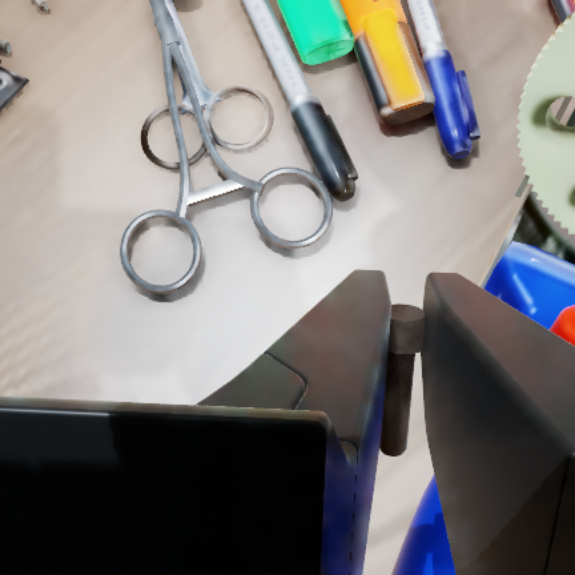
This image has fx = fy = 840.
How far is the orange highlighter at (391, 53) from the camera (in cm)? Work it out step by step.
Actual size ≈ 2.3 cm
Endpoints: (360, 65), (416, 45)
Apparent size = √((416 - 360)² + (65 - 45)²) = 59 px
Distance from the camera = focal length · actual size / apparent size = 840 · 2.3 / 59 = 32.7 cm
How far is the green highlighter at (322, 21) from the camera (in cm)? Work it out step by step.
Actual size ≈ 2.3 cm
Endpoints: (291, 35), (344, 13)
Apparent size = √((344 - 291)² + (35 - 13)²) = 57 px
Distance from the camera = focal length · actual size / apparent size = 840 · 2.3 / 57 = 33.9 cm
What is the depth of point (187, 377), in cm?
31.8
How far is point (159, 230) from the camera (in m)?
0.336
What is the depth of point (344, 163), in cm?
32.6
